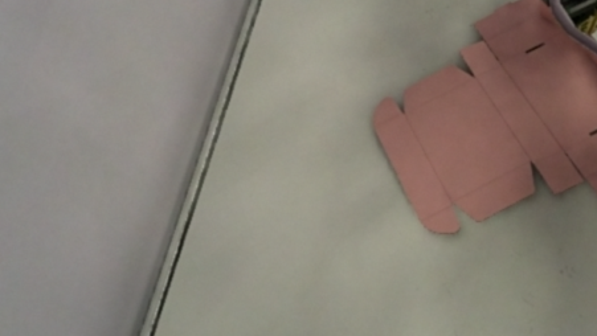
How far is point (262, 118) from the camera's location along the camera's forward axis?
2.692 ft

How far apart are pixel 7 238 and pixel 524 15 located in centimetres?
61.0

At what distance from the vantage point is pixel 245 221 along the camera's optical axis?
73.9 cm

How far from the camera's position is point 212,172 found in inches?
31.50

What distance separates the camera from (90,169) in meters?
0.69

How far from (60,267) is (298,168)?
0.26 meters

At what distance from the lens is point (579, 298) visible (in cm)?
53.9

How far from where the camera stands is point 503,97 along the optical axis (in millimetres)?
681

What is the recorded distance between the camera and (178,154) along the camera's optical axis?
0.82 m

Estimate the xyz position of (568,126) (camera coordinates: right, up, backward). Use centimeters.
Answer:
(30.7, 4.6, -63.2)

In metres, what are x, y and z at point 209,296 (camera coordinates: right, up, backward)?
(-0.088, -0.137, -0.702)

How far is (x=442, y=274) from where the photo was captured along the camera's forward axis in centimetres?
60.7

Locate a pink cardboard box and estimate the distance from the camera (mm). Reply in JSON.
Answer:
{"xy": [493, 126], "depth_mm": 666}

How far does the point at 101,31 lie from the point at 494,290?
50.2 centimetres

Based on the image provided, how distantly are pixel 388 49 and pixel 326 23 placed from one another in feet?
0.40
